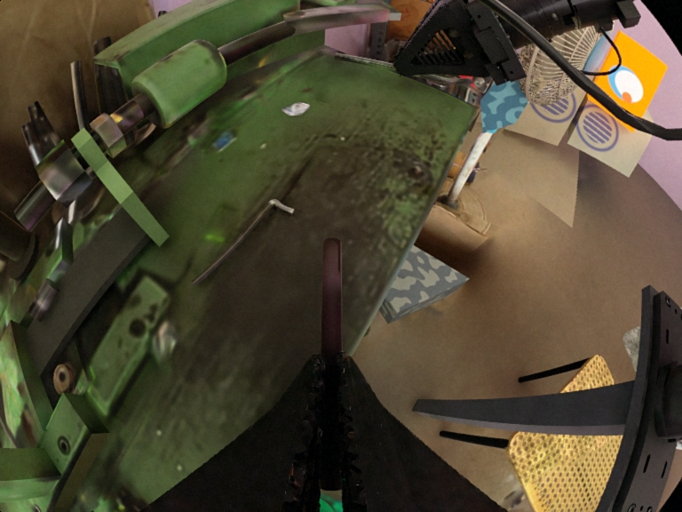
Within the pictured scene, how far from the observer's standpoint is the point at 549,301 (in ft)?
3.167

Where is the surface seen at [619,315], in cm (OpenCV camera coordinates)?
(133.8, 28.4, 93.6)

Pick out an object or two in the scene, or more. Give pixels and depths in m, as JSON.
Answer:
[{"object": "thin bent metal rod", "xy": [207, 272], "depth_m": 0.154}, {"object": "washer", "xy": [64, 374], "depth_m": 0.113}]

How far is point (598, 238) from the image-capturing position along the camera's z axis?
1123 millimetres

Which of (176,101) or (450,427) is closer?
(176,101)

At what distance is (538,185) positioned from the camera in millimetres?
1245

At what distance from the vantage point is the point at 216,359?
0.140 m

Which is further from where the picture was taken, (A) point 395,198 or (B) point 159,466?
(A) point 395,198

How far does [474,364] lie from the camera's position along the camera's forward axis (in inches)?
33.91

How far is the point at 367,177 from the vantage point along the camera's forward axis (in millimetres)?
196

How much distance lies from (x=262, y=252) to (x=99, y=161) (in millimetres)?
105

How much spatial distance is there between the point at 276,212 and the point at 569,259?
1.398 meters

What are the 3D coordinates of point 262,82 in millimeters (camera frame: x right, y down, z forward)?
(-77, -169, 245)

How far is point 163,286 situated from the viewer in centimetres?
15.4

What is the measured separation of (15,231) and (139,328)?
164mm

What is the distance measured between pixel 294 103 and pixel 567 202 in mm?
1587

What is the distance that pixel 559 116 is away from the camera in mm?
1057

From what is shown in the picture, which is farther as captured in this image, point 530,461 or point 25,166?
point 530,461
